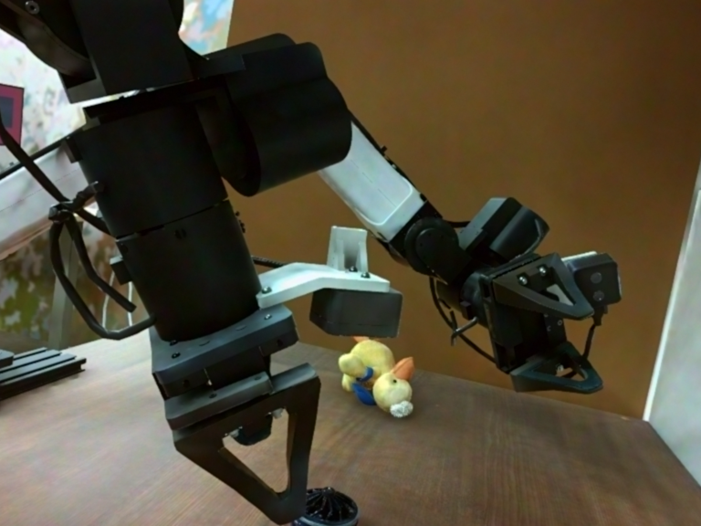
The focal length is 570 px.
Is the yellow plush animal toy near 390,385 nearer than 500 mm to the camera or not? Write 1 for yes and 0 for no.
0
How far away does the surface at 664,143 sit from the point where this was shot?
805 mm.
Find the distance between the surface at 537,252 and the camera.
Depth: 842 mm.
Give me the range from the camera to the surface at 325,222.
It's about 861 mm away.
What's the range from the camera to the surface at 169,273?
Somewhere near 263 mm.
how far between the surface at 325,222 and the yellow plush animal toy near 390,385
I get 277 mm.
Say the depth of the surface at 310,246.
Around 885 mm.
